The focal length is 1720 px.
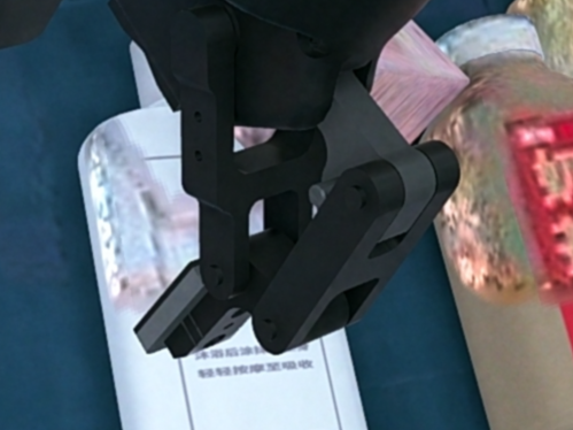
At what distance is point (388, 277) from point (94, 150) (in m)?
0.207

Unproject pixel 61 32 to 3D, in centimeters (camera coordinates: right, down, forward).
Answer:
(-8.0, -6.4, 60.7)

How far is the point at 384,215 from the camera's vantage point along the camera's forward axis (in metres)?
0.345

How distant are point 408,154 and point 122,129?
228mm

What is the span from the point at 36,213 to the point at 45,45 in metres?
0.064

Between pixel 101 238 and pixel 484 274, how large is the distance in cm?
13.4

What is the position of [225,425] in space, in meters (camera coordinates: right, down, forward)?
(-0.019, 0.065, 0.536)

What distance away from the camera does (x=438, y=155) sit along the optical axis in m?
0.353

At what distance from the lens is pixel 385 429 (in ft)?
1.965

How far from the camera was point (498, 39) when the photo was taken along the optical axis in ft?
2.034

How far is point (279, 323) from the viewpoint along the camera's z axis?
0.375 meters

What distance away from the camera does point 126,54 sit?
615 millimetres

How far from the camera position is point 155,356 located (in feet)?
1.767

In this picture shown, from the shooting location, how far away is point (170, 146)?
0.566 m

